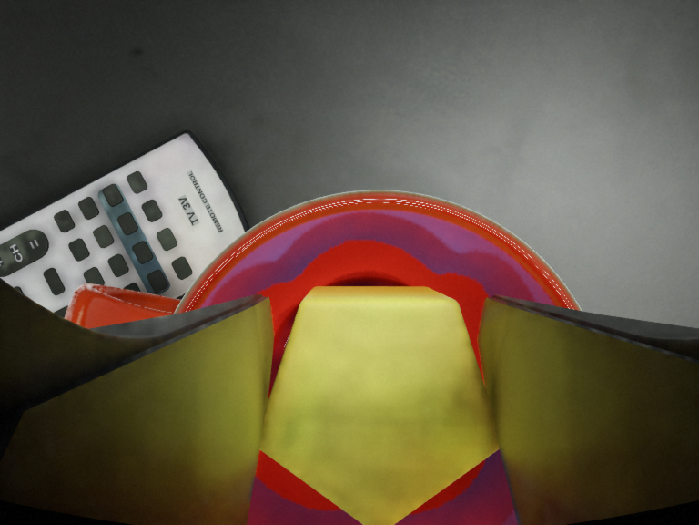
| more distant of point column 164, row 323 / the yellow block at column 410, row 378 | The yellow block at column 410, row 378. |
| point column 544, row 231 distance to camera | 9.9 inches. |
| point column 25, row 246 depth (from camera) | 9.0 inches. |
